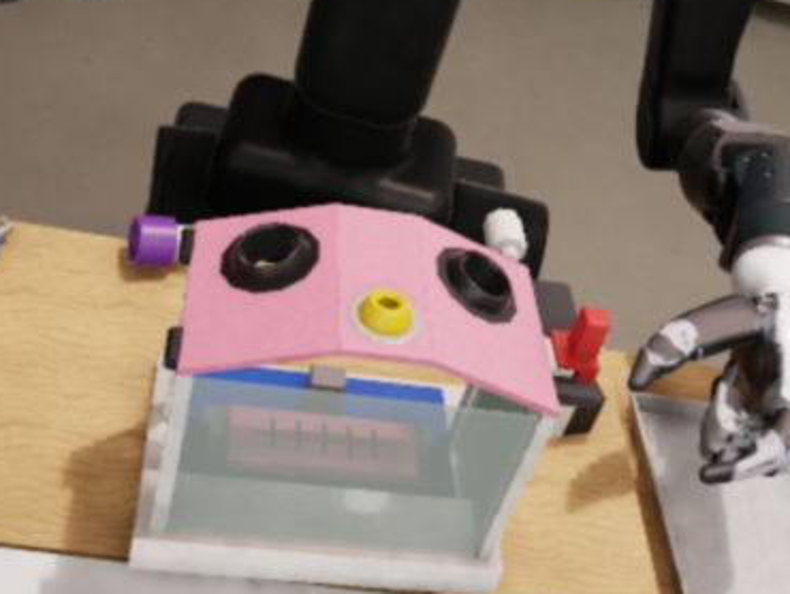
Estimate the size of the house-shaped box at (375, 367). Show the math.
Real size ≈ 20.4 cm
Edge pixels: (359, 585), (388, 211)
Size in the image = √((388 - 359)² + (585 - 211)²) = 375 px
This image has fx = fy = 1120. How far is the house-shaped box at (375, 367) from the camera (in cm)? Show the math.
Depth = focal length · real size / size in the image = 1120 · 20.4 / 375 = 60.9 cm
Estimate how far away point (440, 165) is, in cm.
111.4
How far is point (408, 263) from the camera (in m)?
0.56
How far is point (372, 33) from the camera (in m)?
0.95
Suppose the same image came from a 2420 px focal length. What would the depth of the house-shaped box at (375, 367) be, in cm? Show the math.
Depth = focal length · real size / size in the image = 2420 · 20.4 / 375 = 131.6 cm
